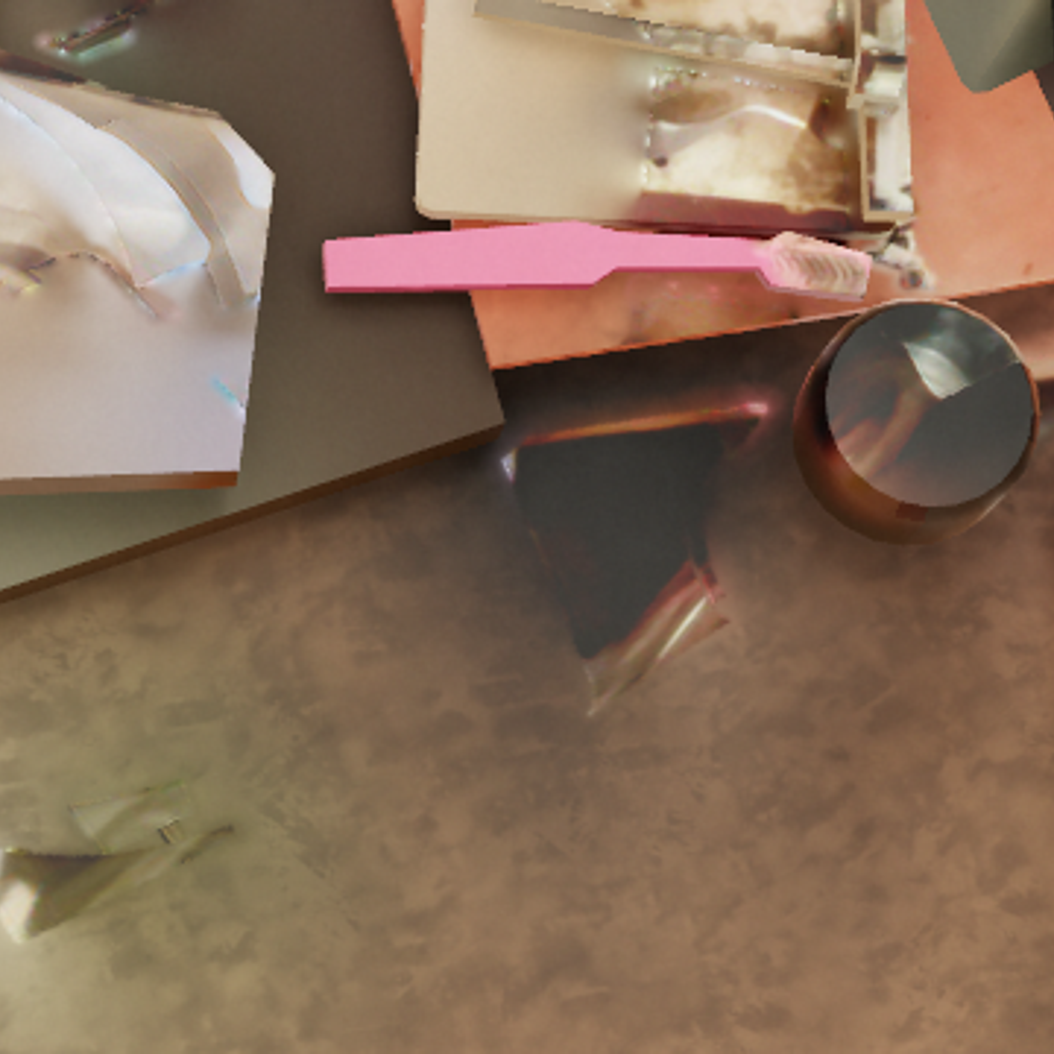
estimated 3D distance, the pink toothbrush seen at (370, 267) to the dark jar seen at (941, 417) - 14.6cm.
viewer distance to the pink toothbrush - 100.6cm.
the dark jar - width - 6.3cm.
